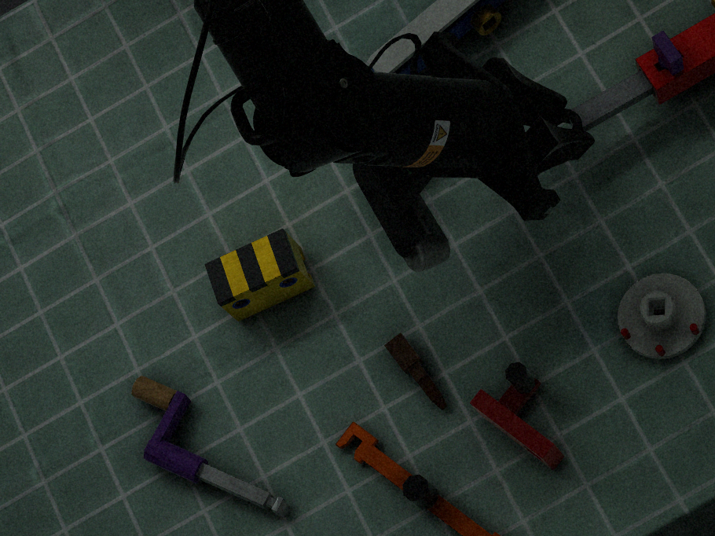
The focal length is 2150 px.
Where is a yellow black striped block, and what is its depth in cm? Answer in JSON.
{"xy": [252, 266], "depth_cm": 146.5}
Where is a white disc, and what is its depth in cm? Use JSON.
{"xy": [676, 339], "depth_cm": 139.9}
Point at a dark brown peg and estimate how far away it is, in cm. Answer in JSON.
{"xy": [420, 376], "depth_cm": 143.8}
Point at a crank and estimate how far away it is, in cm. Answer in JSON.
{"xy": [162, 448], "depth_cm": 146.4}
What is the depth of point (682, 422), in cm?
138.6
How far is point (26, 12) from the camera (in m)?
1.63
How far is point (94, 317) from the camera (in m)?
1.53
